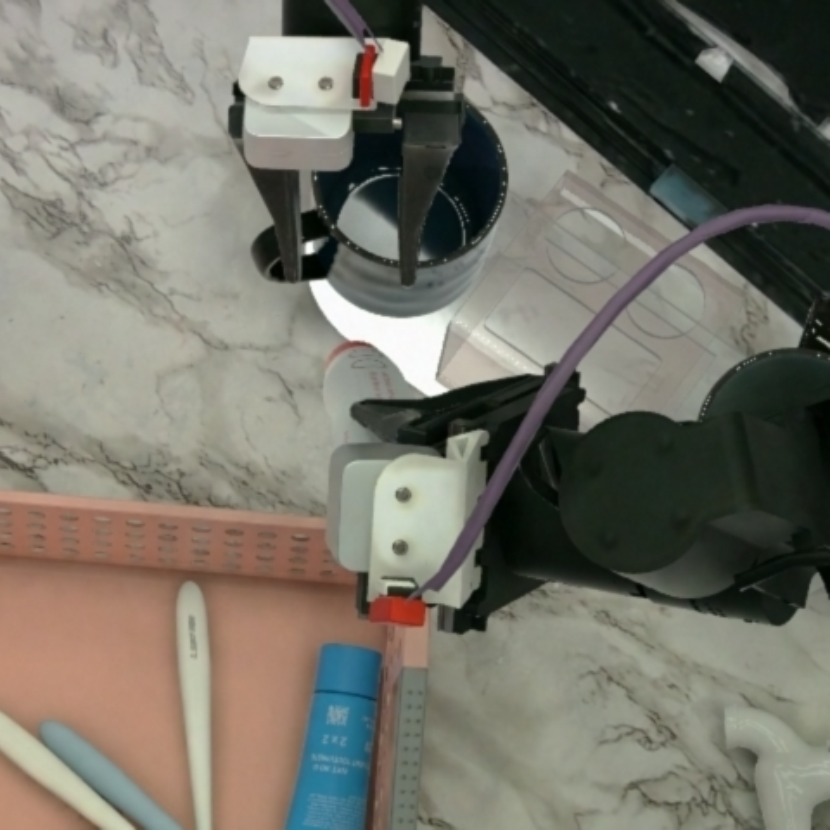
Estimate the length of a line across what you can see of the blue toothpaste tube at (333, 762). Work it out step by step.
Real span: about 3.1 cm
Edges: (300, 759), (369, 766)
Apparent span = sqrt((369 - 300)^2 + (766 - 759)^2) = 69 px
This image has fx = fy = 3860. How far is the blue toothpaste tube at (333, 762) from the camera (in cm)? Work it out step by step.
Depth = focal length * real span / apparent span = 3860 * 3.1 / 69 = 173.4 cm
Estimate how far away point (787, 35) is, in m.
1.880
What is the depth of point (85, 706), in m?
1.770
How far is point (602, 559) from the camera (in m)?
1.330
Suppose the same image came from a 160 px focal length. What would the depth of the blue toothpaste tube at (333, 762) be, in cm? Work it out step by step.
Depth = focal length * real span / apparent span = 160 * 3.1 / 69 = 7.2 cm
